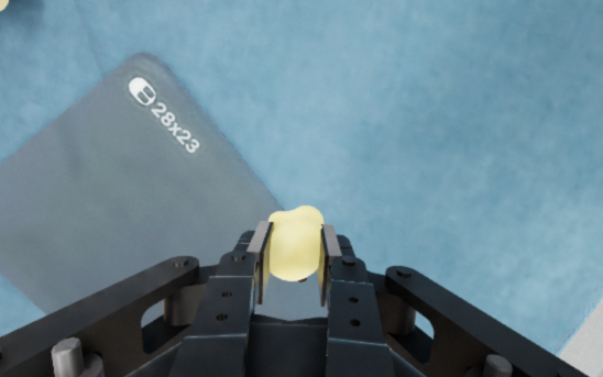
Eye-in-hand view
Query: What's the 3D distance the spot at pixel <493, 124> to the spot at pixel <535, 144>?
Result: Approx. 42 mm
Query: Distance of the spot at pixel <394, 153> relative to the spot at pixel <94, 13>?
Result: Approx. 265 mm
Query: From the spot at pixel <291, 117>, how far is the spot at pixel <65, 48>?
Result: Approx. 187 mm
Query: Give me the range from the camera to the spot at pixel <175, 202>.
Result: Approx. 280 mm
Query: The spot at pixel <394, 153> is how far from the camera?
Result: Approx. 267 mm
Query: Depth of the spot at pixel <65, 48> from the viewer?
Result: Approx. 252 mm
